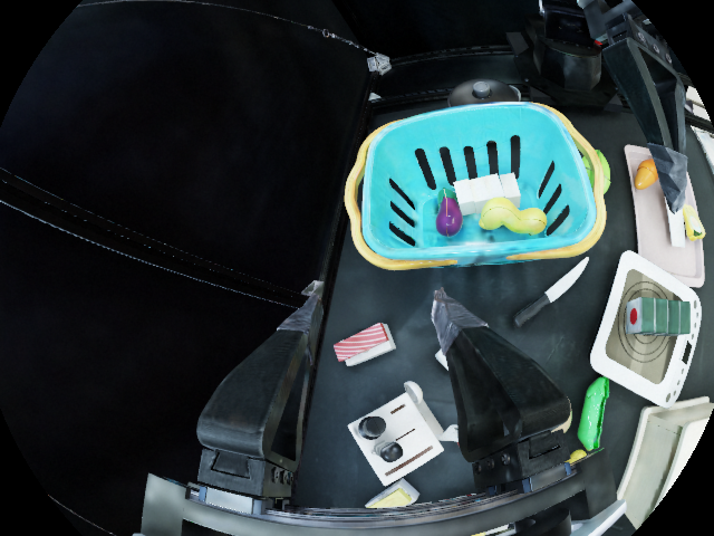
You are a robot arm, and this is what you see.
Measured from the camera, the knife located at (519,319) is 27.4 centimetres away.
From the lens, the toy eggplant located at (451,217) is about 32.4 centimetres away.
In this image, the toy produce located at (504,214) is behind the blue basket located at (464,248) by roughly 7.0 centimetres.
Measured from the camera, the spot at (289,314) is 36.9 centimetres away.
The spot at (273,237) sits 33.5 centimetres from the camera.
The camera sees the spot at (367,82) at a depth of 53.7 centimetres.
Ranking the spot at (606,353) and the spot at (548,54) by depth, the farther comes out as the spot at (548,54).
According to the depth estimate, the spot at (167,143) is 19.1 centimetres from the camera.
